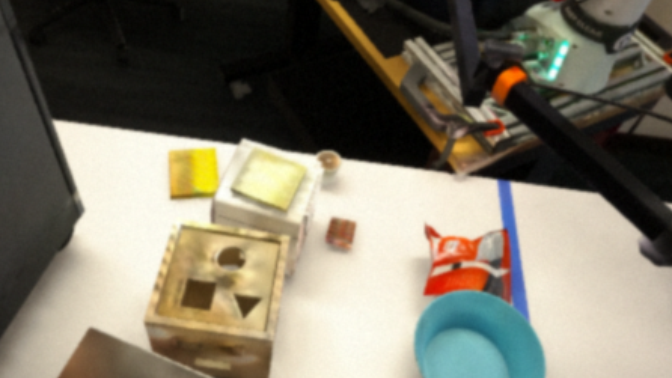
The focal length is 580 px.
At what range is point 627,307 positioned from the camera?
90.1 cm

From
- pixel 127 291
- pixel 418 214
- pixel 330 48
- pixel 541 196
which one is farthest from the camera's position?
pixel 330 48

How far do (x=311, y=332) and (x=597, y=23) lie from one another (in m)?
0.68

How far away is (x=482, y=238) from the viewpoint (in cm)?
86.0

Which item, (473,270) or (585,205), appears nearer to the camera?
(473,270)

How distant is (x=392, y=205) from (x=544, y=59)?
1.430 feet

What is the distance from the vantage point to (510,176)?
1.28 meters

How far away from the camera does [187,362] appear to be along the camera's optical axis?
0.72 meters

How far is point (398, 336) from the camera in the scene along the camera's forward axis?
81.9 cm

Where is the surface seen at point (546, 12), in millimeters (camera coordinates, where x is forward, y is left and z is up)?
(1056, -381, 319)

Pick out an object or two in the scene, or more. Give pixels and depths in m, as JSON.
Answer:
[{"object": "blue bowl", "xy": [504, 369], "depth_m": 0.809}, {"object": "red snack bag", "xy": [479, 261], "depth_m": 0.822}, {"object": "wooden shape sorter cube", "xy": [228, 348], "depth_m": 0.682}]

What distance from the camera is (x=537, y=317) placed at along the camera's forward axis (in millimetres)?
869

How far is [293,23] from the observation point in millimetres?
2002

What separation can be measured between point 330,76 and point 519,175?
86.0 cm

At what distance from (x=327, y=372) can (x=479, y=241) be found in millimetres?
292

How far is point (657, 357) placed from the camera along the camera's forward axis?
85.5cm

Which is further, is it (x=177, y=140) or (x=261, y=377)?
(x=177, y=140)

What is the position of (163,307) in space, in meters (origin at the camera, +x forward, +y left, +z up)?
(0.651, 0.193, -0.133)
